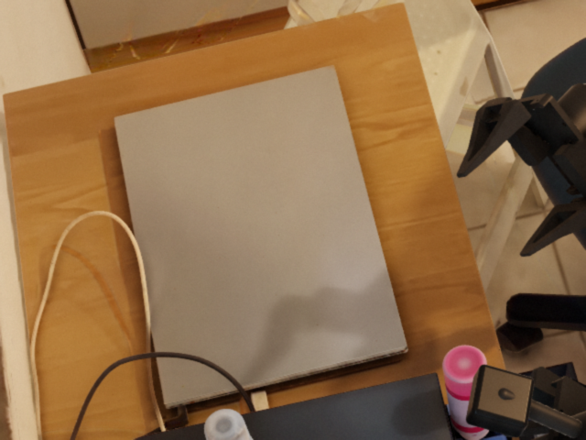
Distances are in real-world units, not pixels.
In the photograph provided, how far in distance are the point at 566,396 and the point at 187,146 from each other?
0.74 metres

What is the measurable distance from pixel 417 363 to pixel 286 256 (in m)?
0.18

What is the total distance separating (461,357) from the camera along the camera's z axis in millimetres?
1746

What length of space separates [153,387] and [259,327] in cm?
11.9

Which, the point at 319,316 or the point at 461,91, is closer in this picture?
the point at 319,316

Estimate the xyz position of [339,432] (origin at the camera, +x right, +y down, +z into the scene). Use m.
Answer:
(0.040, 0.182, 1.786)

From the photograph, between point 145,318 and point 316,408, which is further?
point 145,318

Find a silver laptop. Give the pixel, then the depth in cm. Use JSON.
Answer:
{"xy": [208, 220], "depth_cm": 213.0}

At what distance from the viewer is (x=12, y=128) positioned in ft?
7.42

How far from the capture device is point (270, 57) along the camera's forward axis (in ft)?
7.44

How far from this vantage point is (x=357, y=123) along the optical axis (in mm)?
2201

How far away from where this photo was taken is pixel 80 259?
7.055ft

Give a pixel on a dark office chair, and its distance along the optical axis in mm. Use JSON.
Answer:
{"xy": [548, 307], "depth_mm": 2917}

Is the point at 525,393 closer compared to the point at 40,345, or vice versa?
the point at 525,393

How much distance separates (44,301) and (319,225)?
0.29 m

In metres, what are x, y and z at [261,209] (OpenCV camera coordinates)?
(-0.032, -0.011, 2.128)

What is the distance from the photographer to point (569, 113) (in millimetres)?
1832

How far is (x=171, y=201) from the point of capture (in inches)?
84.65

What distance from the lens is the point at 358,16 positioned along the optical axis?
2.29m
